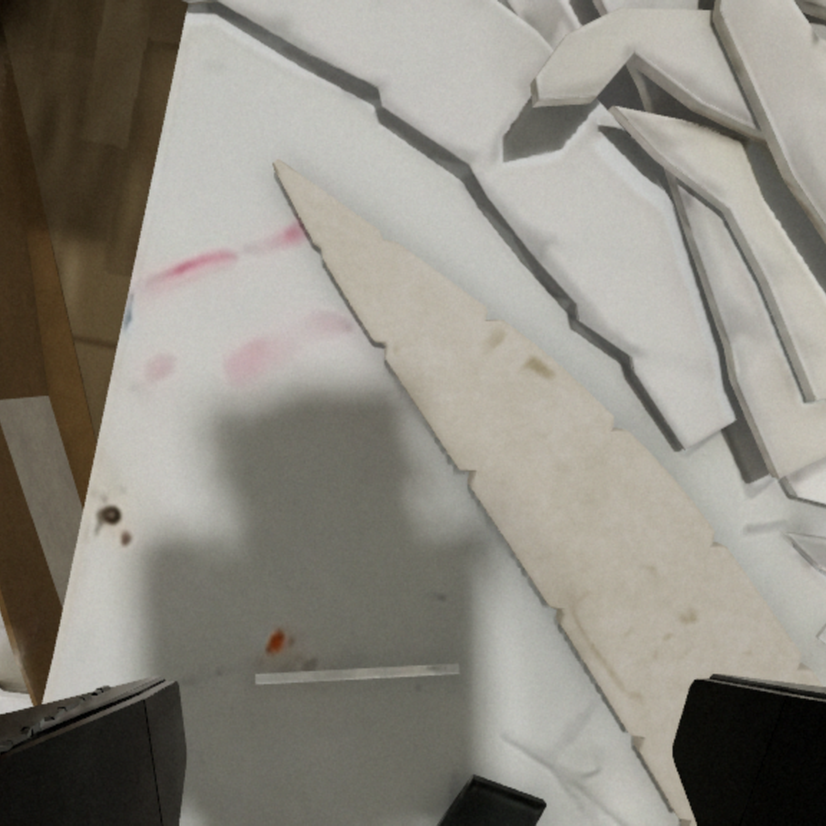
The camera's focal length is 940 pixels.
Prompt: Measure the sideways offset of the bent white shard at pixel <671, 39> from the jaws. I need it in cm. A rough figure will do.
Response: right by 9 cm

Prompt: How far are the gripper fingertips from the thin white strip at pixel <300, 677>? I need it in cm. A rough figure will do.
Response: 24 cm

Prompt: How far from the camera would you say the bent white shard at pixel <671, 39> is? I need it in cm. A rough figure will do.
Response: 27 cm

Prompt: Looking at the wrist feed, should the fingers be moved up or down to point at the bent white shard at pixel <671, 39>?
Response: up

